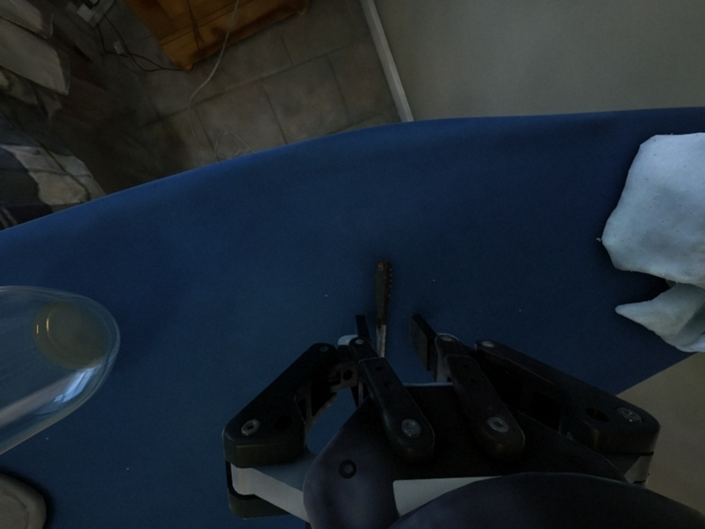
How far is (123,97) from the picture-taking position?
927mm

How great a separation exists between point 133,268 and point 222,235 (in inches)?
2.74

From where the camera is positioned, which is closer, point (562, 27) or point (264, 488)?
point (264, 488)

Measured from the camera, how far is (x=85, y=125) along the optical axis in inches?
29.33

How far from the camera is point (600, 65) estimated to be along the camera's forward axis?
34.4 centimetres

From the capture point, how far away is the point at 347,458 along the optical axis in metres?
0.060

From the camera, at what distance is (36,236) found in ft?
0.515

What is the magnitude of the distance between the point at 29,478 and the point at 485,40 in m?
0.944

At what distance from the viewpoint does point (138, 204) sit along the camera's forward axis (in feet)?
0.512

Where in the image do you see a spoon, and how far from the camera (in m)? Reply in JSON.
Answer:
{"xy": [382, 272], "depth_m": 0.168}

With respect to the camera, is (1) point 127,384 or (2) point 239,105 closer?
(1) point 127,384

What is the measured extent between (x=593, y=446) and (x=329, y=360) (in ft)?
0.305

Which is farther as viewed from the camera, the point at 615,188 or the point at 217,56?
the point at 217,56

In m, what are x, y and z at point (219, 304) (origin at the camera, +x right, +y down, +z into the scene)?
(-0.101, 0.031, 0.170)

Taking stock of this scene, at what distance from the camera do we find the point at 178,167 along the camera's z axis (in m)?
0.992

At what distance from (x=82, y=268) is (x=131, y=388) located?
3.90 inches

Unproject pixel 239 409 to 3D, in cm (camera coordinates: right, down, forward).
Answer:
(-9.3, 11.9, 18.4)

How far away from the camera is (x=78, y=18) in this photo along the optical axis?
0.916 meters
